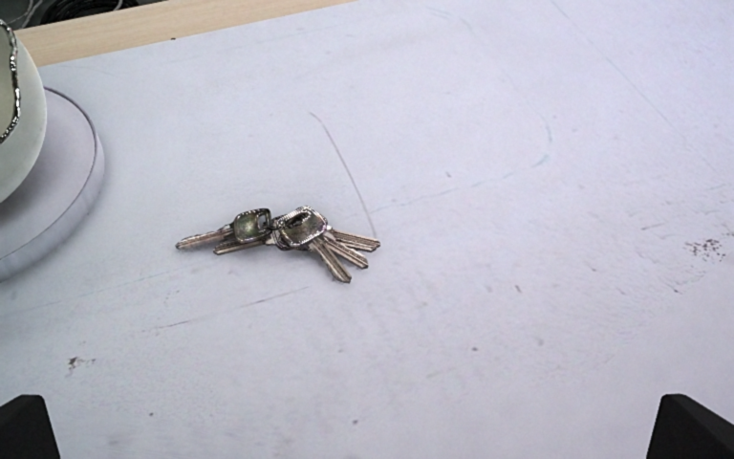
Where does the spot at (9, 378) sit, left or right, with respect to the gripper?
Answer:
left
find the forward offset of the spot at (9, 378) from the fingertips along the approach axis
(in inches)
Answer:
7.6 in
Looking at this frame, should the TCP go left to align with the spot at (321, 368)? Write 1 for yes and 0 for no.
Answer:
1
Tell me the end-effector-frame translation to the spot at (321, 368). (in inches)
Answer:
left 0.8 in, down 6.1 in, forward 7.7 in
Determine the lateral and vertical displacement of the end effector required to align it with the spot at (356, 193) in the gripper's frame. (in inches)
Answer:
left 0.1 in, down 4.6 in
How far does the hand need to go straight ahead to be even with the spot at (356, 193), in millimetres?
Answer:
303 mm
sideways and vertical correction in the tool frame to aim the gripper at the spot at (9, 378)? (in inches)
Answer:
left 6.6 in, down 6.2 in
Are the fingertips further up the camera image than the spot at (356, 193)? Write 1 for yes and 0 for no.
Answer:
0
